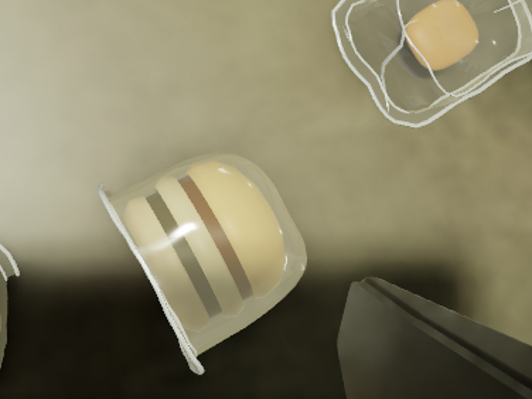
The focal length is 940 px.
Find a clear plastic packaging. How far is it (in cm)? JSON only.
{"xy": [425, 31], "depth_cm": 18.4}
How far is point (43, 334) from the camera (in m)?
0.19
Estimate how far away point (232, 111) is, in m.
0.20
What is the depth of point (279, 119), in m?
0.20
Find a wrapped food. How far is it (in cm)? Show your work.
Location: (255, 252)
Endpoints: (174, 165), (254, 319)
Span in the image = sqrt((254 - 174)**2 + (319 - 165)**2) = 174 px
Real span ~ 3.1 cm
Distance from the camera = focal length * real span / span in the image = 940 * 3.1 / 174 = 16.7 cm
